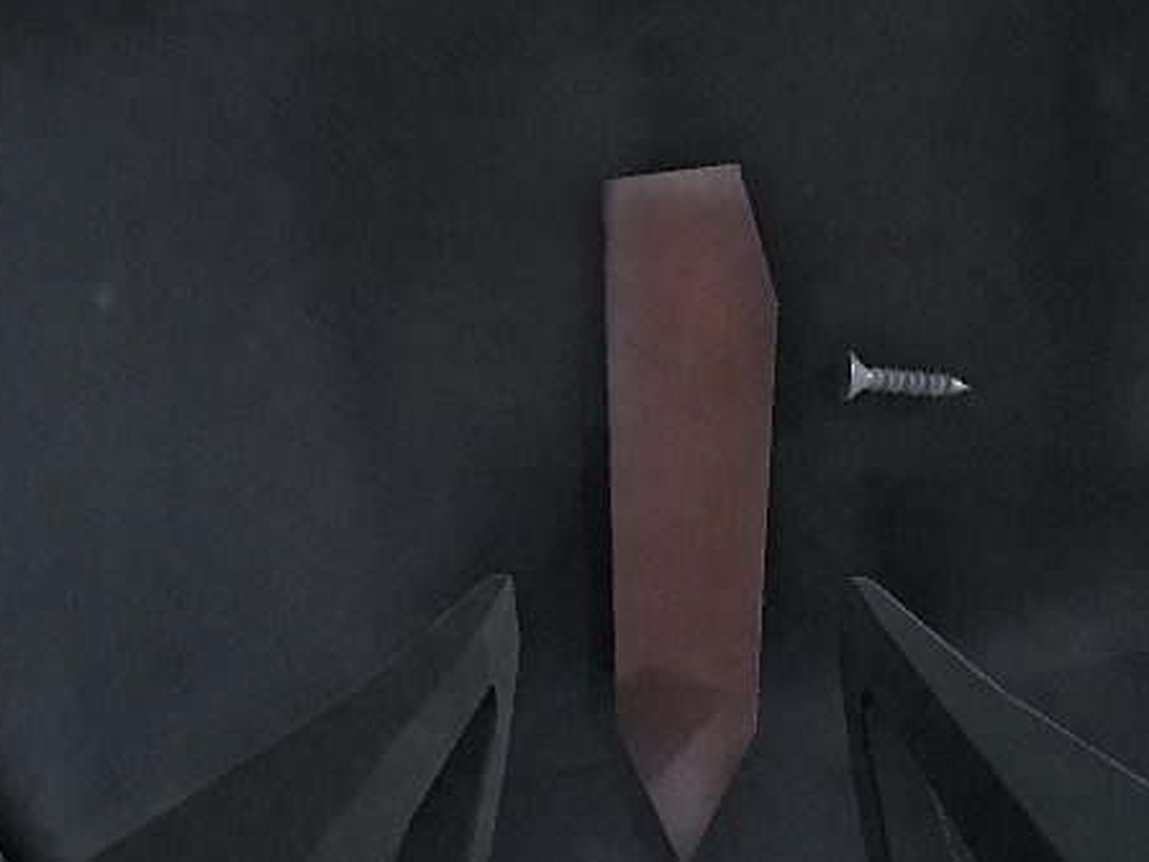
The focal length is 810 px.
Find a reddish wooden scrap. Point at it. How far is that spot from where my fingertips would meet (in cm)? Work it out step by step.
Where the fingertips would meet: pixel (679, 614), depth ≈ 11.5 cm
Reddish wooden scrap: pixel (691, 229), depth ≈ 11.8 cm
Forward = object depth - fingertip depth = 11.8 - 11.5 = 0.3 cm
Right of the fingertips ≈ 0.2 cm
Down from the fingertips ≈ -5.5 cm
Distance = √(forward² + right² + down²) = √(0.3² + 0.2² + (-5.5)²) = 5.5 cm
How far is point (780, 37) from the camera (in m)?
0.117
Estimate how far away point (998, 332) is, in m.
0.124
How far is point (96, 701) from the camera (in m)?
0.132
